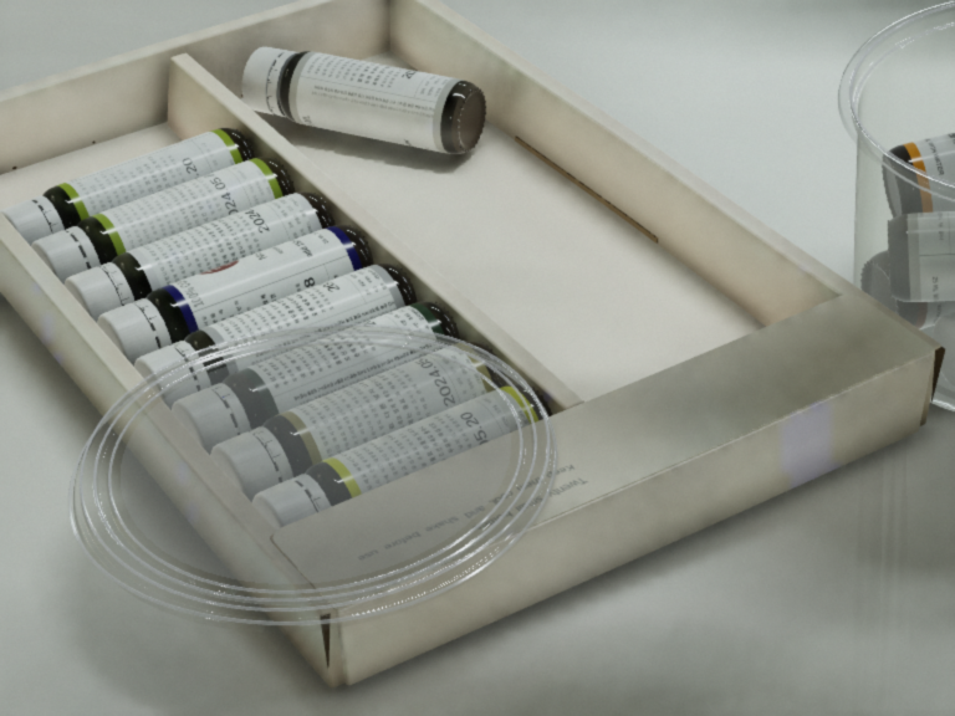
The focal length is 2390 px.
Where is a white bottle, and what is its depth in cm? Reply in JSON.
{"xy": [396, 91], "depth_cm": 75.6}
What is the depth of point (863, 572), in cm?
58.8
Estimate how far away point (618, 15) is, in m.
0.845
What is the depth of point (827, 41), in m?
0.820
